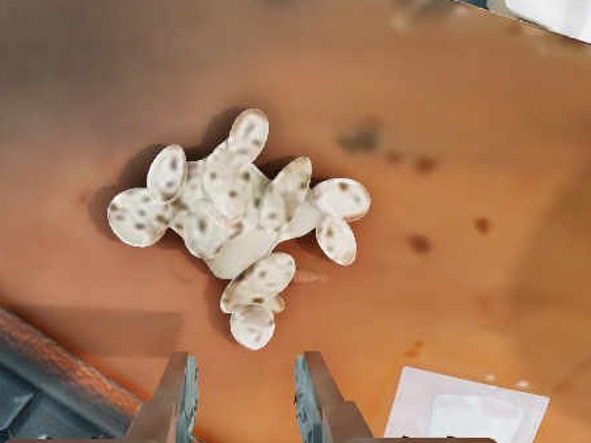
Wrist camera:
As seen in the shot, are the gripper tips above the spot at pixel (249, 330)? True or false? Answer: false
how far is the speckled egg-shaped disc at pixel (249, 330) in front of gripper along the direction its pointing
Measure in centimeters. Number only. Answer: 2.3
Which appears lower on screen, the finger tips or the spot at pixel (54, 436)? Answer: the spot at pixel (54, 436)
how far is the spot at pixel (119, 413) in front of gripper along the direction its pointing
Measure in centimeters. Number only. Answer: 1.8
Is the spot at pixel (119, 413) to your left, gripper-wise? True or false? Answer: true
